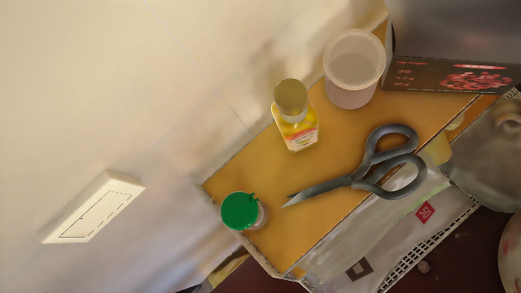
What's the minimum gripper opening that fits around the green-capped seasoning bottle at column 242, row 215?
Approx. 42 millimetres
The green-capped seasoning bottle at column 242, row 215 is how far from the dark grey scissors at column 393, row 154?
Approx. 213 millimetres
